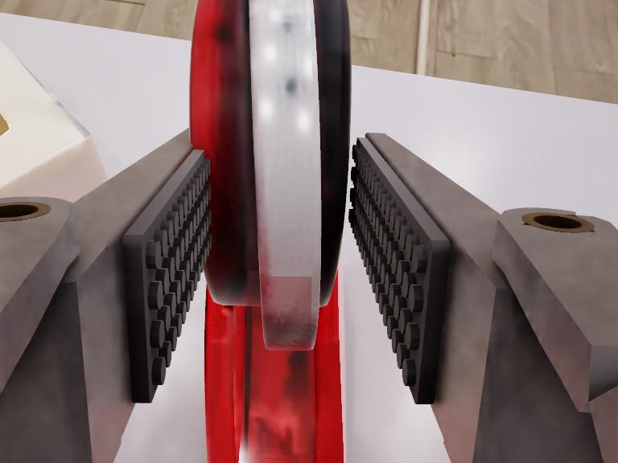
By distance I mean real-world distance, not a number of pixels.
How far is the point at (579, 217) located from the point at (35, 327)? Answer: 1.8 in
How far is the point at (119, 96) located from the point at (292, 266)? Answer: 13.9 in
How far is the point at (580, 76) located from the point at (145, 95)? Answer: 59.6 in
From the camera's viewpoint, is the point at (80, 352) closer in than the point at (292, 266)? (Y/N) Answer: Y
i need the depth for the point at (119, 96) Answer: 16.8 in
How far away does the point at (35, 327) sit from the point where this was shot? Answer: 1.5 in
